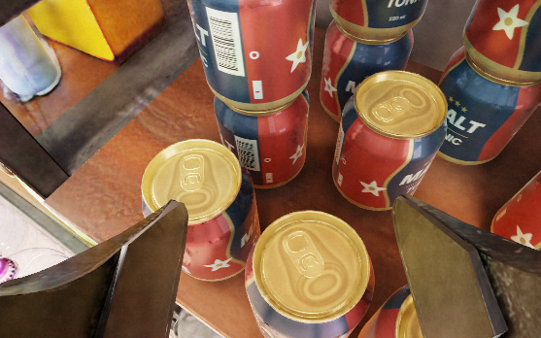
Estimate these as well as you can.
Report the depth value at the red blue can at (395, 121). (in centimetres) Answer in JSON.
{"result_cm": 21.9}
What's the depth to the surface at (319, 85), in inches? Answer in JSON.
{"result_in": 14.3}
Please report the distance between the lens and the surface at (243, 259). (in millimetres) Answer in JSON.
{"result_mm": 234}
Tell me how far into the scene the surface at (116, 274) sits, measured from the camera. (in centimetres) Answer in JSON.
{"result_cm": 9.4}
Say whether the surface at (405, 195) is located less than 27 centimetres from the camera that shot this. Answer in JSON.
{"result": true}
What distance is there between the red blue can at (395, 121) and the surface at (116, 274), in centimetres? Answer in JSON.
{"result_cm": 17.8}
